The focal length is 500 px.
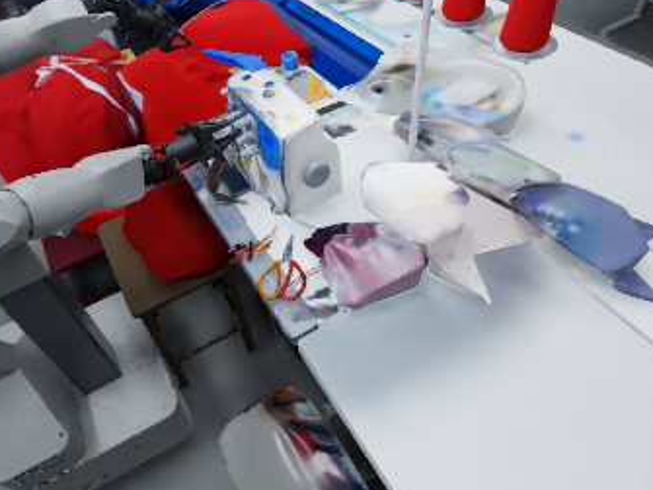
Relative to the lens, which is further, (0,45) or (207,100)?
(207,100)

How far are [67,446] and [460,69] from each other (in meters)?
1.392

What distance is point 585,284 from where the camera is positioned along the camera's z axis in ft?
3.410

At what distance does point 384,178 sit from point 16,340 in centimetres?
108.8

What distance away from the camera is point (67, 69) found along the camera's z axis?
1.569m

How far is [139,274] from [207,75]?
2.134 feet

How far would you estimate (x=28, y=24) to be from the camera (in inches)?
38.78

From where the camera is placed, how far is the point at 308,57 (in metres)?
1.585

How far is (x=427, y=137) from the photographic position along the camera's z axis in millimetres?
1164

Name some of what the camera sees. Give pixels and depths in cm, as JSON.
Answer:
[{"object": "white overlock machine", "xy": [293, 122], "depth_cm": 101.6}]

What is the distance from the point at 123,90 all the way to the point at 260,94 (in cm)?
80.9

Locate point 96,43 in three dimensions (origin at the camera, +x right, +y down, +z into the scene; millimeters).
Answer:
(-848, -737, 1697)

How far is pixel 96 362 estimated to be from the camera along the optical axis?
135.1cm

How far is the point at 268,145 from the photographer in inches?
41.88

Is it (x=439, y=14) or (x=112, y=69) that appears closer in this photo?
(x=439, y=14)

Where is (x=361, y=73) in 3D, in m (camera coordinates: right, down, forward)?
(0.092, -0.516, 1.498)

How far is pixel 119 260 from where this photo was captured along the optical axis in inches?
55.20
